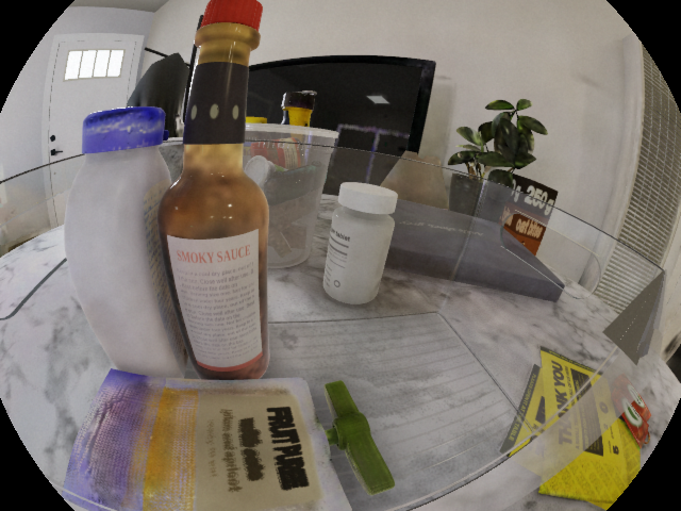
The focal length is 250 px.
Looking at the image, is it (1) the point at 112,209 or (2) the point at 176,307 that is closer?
(1) the point at 112,209

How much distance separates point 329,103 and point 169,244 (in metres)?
0.936

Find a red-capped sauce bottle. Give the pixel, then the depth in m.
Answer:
(231,242), 0.084 m

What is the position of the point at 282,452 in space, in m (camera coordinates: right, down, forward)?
(-0.023, 0.080, 0.079)

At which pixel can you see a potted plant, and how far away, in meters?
(515, 141), 0.491 meters

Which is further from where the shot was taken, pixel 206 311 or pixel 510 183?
pixel 510 183

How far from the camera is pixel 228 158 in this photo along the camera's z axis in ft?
0.268

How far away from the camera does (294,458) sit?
78 mm

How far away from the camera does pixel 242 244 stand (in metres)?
0.087

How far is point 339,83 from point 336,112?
11.8cm

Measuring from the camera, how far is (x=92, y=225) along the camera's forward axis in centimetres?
5.7

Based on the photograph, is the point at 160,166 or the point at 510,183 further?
the point at 510,183

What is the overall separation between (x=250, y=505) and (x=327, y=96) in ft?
3.377

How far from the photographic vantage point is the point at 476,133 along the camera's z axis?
2.231 ft

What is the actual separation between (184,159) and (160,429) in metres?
0.108

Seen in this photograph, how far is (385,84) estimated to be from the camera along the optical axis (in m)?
0.723

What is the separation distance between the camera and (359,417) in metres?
0.095

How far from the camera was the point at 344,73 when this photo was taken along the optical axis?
0.771 metres

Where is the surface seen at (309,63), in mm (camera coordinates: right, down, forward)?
(-126, -769, 812)
